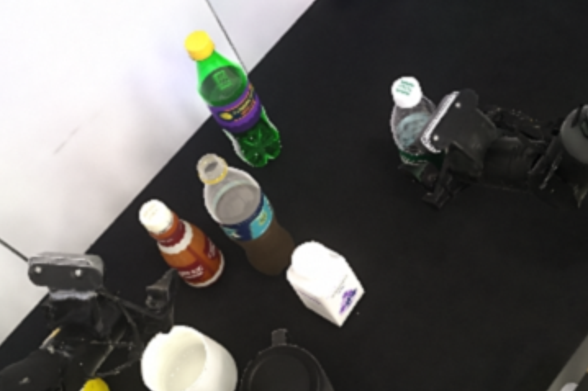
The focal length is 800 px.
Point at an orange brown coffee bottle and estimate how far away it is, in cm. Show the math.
Position in the image: (180, 251)
Opposite edges: (164, 258), (196, 226)
Apparent size = sqrt((196 - 164)^2 + (258 - 226)^2) = 45 px
Actual size: about 5.4 cm
Distance from the camera = focal length * actual size / apparent size = 800 * 5.4 / 45 = 96.0 cm
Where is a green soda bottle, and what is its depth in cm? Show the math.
Position in the image: (238, 92)
Opposite edges: (209, 109), (251, 85)
Apparent size = sqrt((251 - 209)^2 + (109 - 85)^2) = 48 px
Actual size: about 6.1 cm
Distance from the camera = focal length * actual size / apparent size = 800 * 6.1 / 48 = 101.7 cm
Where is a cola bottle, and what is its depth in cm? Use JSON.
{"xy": [271, 257], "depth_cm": 98.1}
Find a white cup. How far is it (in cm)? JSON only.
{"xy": [199, 370], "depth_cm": 96.2}
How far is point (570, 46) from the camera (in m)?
1.060
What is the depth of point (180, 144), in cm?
116.7
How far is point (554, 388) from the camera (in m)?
0.906
